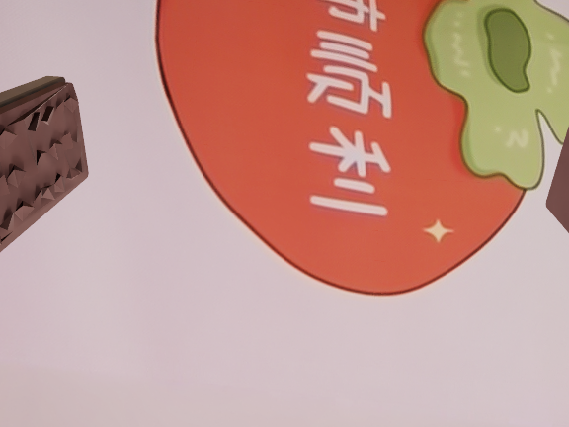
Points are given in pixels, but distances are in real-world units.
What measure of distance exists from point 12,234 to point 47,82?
0.096 ft

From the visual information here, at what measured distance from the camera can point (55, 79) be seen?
94 mm

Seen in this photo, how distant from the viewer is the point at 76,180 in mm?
99

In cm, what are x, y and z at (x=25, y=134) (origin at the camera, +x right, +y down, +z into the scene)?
(-4.1, -1.3, 8.1)

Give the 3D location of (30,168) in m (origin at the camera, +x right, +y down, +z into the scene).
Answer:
(-0.041, -0.007, 0.082)

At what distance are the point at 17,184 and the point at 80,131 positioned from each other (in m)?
0.024

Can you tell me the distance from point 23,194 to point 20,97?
0.63 inches

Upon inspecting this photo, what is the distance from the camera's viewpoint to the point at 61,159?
0.093 m

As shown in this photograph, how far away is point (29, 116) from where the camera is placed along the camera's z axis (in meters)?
0.082

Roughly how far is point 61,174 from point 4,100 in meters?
0.017

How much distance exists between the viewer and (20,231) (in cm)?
8.2

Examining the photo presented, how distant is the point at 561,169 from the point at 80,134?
94 mm

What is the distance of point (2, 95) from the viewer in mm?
82

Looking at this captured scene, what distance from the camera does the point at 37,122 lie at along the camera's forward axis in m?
0.083

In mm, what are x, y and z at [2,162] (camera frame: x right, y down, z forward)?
(-42, -8, 76)

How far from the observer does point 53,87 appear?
0.297 ft

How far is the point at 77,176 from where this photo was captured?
9.9 cm
